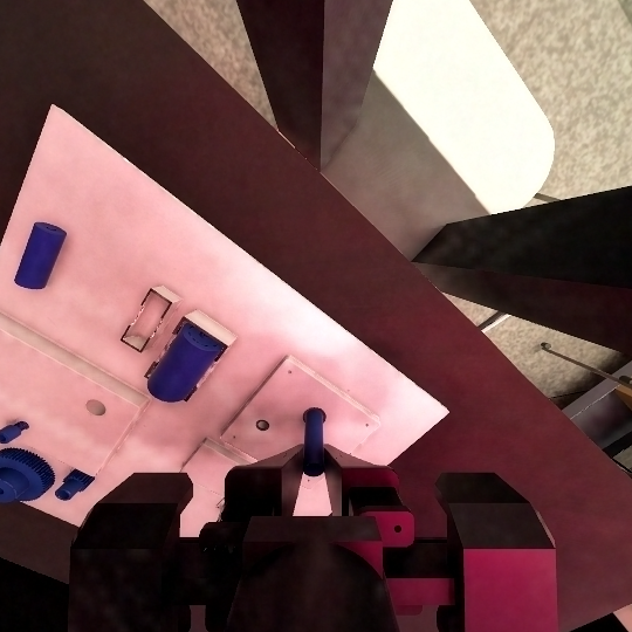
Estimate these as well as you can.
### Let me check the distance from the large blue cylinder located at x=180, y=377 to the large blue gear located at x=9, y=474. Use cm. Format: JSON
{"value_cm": 23.3}

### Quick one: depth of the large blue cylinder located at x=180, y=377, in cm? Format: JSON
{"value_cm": 16.4}

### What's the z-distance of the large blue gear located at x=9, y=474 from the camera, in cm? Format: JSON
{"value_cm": 21.8}

